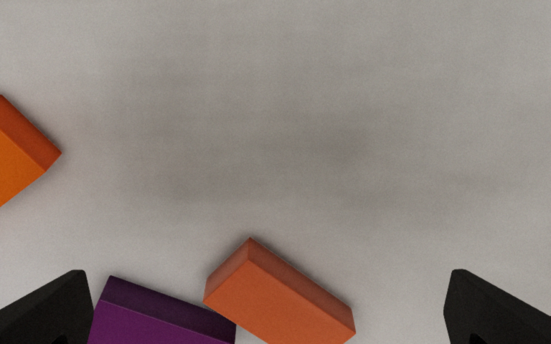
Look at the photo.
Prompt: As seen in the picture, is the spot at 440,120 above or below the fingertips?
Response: In the picture, the spot at 440,120 is above the fingertips.

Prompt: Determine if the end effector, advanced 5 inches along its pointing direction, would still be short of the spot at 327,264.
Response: No

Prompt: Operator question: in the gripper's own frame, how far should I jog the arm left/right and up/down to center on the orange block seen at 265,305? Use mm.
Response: To line the gripper up with the orange block seen at 265,305 in its own frame, it should move 2 millimeters to the left and 55 millimeters down.

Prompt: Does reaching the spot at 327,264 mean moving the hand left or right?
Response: My answer: right.

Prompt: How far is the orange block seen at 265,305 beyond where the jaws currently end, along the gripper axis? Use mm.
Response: Something like 53 millimeters.

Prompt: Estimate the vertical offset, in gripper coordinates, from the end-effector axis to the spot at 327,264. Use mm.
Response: For the arm to point straight at the spot at 327,264, its up/down shift in the gripper's frame is 47 millimeters down.

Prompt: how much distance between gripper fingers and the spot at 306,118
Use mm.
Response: The fingertips are 71 millimeters from the spot at 306,118.

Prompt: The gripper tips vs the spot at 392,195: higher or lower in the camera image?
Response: The gripper tips are lower in the camera image.

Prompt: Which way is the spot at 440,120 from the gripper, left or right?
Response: Looks like right.

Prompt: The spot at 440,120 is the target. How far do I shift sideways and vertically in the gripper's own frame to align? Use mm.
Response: In the gripper's frame, pointing the fingers straight at the spot at 440,120 calls for a shift of 60 millimeters to the right and 16 millimeters up.

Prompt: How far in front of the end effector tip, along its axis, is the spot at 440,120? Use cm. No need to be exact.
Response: 7 centimeters in the pointing direction.

